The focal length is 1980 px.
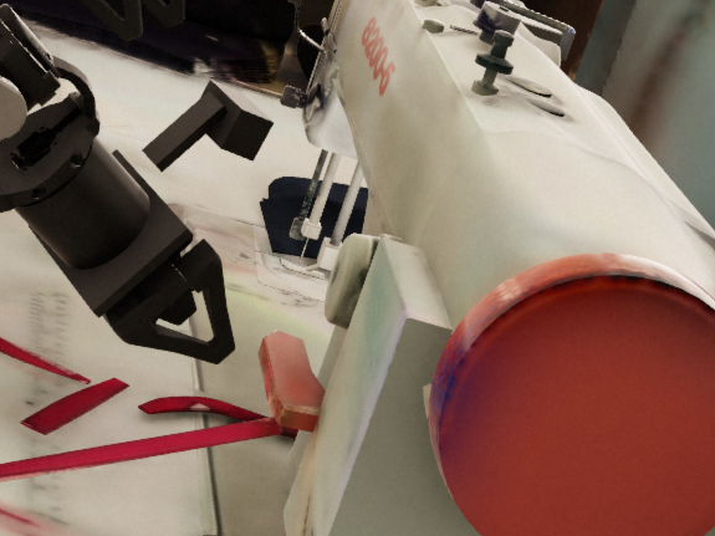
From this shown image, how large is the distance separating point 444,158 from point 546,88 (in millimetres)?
107

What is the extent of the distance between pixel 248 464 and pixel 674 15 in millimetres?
1096

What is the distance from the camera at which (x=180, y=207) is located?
1490mm

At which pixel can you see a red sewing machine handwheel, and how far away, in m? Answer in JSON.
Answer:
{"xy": [587, 369], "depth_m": 0.791}

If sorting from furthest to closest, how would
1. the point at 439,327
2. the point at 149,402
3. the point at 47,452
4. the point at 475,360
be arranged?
the point at 149,402, the point at 47,452, the point at 439,327, the point at 475,360

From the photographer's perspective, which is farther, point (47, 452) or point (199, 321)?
point (199, 321)

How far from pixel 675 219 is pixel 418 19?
0.262 meters

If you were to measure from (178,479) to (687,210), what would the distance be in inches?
11.97

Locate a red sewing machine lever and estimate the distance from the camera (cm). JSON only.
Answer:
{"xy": [300, 404], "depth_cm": 96.2}

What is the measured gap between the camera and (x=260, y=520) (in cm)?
104.4

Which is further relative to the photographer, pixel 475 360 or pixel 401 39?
pixel 401 39

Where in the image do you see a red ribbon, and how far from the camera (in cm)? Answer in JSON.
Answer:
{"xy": [219, 408], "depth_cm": 114.8}

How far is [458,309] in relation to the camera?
0.847 m

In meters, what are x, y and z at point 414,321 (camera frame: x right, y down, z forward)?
(0.024, 0.023, 0.841)

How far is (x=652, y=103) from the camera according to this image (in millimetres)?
2090

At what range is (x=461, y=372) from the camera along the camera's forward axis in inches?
31.13

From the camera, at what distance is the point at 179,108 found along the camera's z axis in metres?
1.745

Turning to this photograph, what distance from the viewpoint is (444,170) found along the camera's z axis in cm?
94.7

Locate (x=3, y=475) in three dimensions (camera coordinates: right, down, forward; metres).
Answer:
(-0.171, 0.100, 0.961)

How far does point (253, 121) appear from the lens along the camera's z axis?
3.443ft
